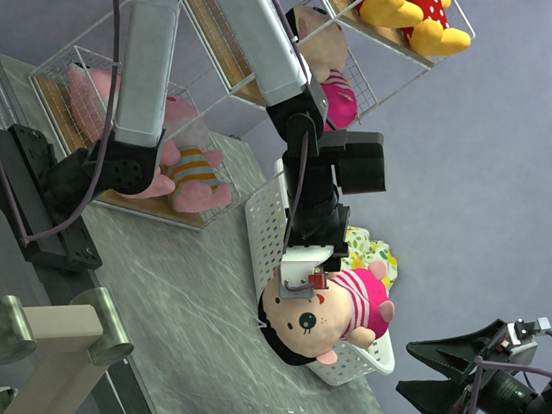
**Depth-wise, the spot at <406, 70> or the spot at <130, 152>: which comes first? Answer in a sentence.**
Between the spot at <406, 70> and the spot at <130, 152>, the one more in the foreground is the spot at <130, 152>.

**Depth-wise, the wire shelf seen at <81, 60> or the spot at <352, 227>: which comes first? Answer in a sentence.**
Between the wire shelf seen at <81, 60> and the spot at <352, 227>, the one more in the foreground is the wire shelf seen at <81, 60>.

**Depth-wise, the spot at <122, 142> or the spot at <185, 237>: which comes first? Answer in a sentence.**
Between the spot at <122, 142> and the spot at <185, 237>, the one more in the foreground is the spot at <122, 142>.

